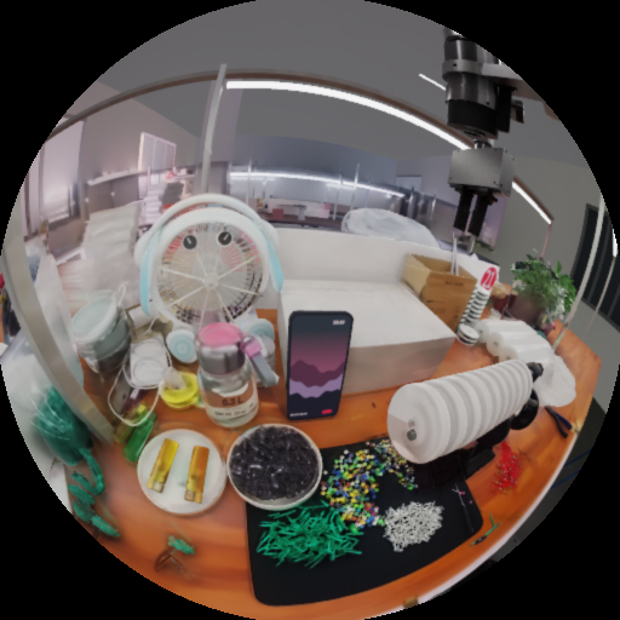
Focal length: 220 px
### In this picture, how far from the camera is the black work mat located at column 375, row 541?
Options: 6.8 cm | 13.3 cm
13.3 cm

### I want to know how far the clear water bottle located at column 227, row 411 is from the potted plant located at column 545, row 283.
Options: 109.6 cm | 212.6 cm
109.6 cm

### I want to know how far the surface at column 368, row 366 is from the camera.
Options: 54.0 cm | 30.4 cm | 17.2 cm
30.4 cm

